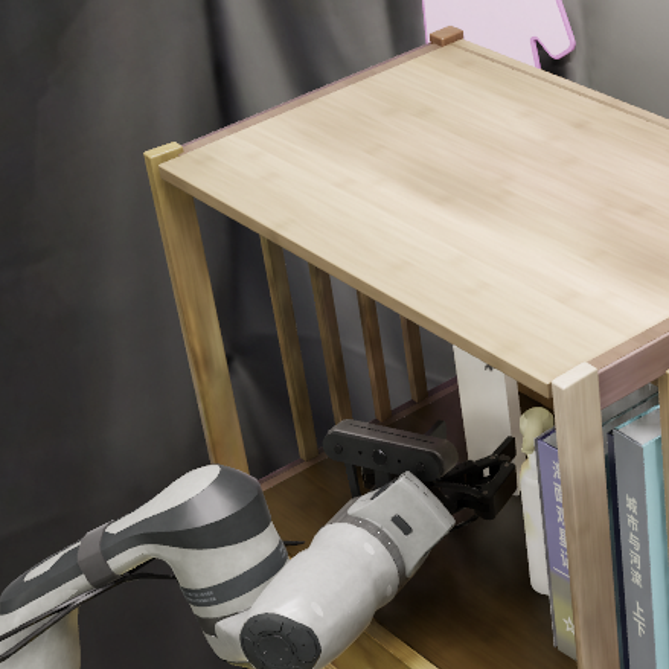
Which is nearer to the camera, would you say: the spot at pixel (25, 610) or the spot at pixel (441, 389)?
Answer: the spot at pixel (25, 610)
How far is the spot at pixel (162, 176) from me, looking through this camera?
Answer: approx. 1.73 meters
Quick one: depth of the spot at pixel (208, 573)?
Answer: approx. 1.63 meters
In three-dimensional space, how far apart are the spot at pixel (563, 89) and the spot at pixel (127, 552)?
Answer: approx. 0.58 meters
the depth at the spot at pixel (220, 360)?
Answer: approx. 1.85 meters
In this picture, how far from the camera is the spot at pixel (563, 89)?
Answer: approx. 1.75 meters
the depth at the spot at pixel (127, 552)?
Answer: approx. 1.65 meters
